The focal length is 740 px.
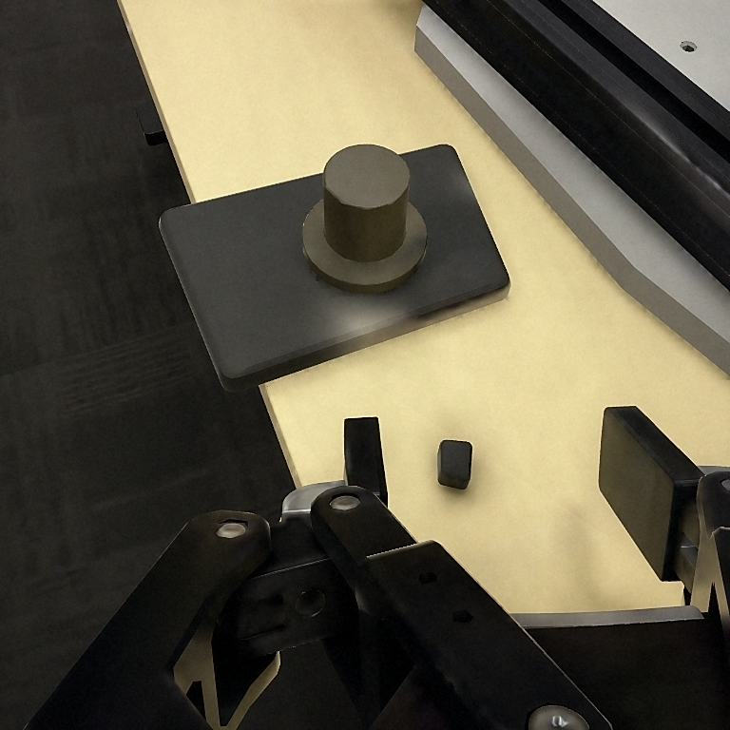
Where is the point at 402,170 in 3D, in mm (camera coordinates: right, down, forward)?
(10, -53, 202)

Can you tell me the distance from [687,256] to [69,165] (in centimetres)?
117.0

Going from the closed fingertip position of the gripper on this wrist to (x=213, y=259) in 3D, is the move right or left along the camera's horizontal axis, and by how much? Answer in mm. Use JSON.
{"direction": "left", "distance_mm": 74}

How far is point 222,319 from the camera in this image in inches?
8.37

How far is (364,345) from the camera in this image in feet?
0.71

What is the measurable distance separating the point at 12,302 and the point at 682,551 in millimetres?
1106

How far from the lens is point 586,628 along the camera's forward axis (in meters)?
0.10

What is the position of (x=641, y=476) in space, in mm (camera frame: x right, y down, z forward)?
(55, 22, 147)

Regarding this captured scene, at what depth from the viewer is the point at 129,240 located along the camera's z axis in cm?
113.4

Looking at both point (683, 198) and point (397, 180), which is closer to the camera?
point (397, 180)

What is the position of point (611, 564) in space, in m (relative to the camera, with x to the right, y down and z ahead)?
(0.063, 0.051, 0.189)

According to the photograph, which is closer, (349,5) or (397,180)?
(397,180)

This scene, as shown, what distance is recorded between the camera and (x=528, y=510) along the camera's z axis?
19.5 centimetres

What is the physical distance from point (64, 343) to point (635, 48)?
95.9 centimetres

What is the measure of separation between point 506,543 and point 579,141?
134mm

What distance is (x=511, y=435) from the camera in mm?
205

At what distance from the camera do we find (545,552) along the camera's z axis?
190mm

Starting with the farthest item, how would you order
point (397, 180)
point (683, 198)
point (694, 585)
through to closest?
point (683, 198)
point (397, 180)
point (694, 585)

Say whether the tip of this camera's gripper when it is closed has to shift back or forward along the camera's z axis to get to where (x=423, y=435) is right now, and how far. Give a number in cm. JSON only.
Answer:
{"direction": "forward", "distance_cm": 3.2}

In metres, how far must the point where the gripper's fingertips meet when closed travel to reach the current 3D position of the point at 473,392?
0.04

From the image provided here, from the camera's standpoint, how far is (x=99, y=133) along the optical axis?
1.24m

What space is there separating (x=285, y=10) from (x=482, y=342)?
16.6cm

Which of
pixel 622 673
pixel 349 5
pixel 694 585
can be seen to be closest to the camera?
pixel 622 673

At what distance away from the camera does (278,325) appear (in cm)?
21.2

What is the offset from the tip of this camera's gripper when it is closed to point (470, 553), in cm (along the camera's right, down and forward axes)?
(-0.1, 2.9, 1.6)

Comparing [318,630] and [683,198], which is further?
[683,198]

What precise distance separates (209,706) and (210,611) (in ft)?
0.04
